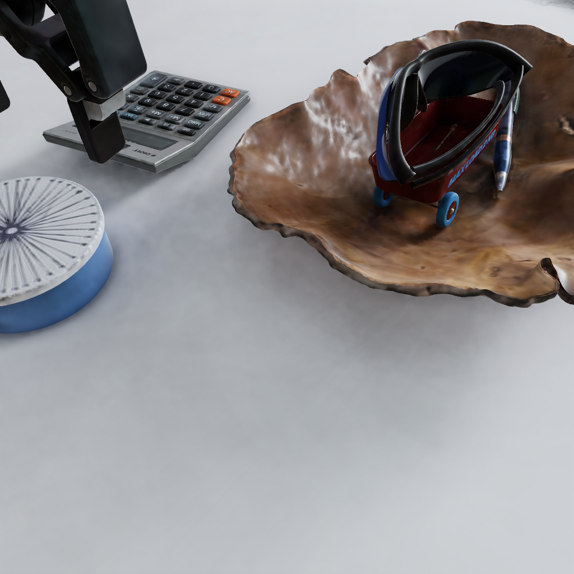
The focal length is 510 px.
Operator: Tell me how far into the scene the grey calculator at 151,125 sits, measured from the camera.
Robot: 15.6 inches, roughly.
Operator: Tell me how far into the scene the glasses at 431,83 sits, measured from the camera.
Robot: 12.6 inches, roughly.
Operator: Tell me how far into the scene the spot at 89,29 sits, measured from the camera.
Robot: 8.0 inches, roughly.
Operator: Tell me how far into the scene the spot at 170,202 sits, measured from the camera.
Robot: 14.2 inches, roughly.
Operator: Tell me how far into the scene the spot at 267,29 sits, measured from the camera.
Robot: 21.3 inches, roughly.
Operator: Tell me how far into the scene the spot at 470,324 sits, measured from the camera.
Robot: 11.2 inches, roughly.
